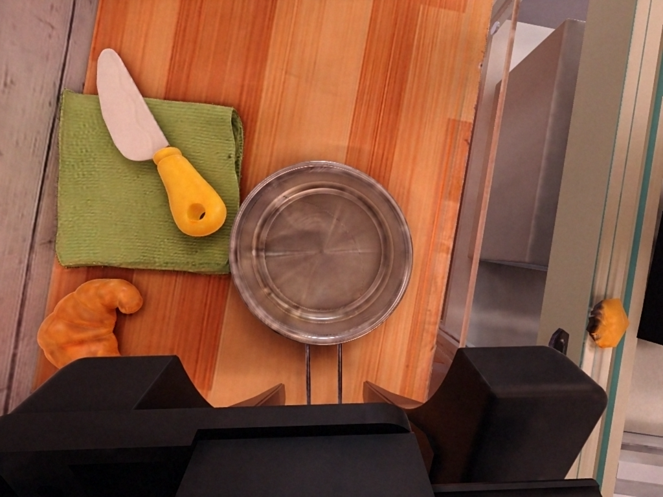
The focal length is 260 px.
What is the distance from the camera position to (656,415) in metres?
0.227

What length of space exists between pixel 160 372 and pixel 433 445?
6.1cm

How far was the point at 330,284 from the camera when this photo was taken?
16.8cm

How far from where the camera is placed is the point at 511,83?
1.507ft

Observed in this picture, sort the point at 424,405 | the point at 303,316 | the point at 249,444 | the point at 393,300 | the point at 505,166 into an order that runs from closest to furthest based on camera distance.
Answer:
the point at 249,444
the point at 424,405
the point at 393,300
the point at 303,316
the point at 505,166

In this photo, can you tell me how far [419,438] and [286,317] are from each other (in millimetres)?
100

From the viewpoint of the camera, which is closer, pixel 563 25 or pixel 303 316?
pixel 303 316

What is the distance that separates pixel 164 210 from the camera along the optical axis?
0.518 ft

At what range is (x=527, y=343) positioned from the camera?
517mm

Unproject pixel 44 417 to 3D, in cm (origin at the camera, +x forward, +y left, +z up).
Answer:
(3.6, 3.9, -2.3)

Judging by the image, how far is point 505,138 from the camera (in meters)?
0.450

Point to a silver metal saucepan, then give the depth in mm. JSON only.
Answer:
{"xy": [337, 274], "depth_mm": 169}

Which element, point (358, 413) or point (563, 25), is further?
point (563, 25)

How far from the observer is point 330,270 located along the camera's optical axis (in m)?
0.169

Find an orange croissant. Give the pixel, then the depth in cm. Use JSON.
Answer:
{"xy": [87, 313], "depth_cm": 14.6}

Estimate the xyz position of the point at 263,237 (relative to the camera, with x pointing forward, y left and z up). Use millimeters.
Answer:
(166, 43, 7)

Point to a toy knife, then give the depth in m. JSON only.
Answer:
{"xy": [119, 110], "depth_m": 0.152}

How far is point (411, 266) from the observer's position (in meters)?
0.140

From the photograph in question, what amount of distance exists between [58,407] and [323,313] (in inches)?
5.32

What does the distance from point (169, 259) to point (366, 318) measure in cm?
12.4
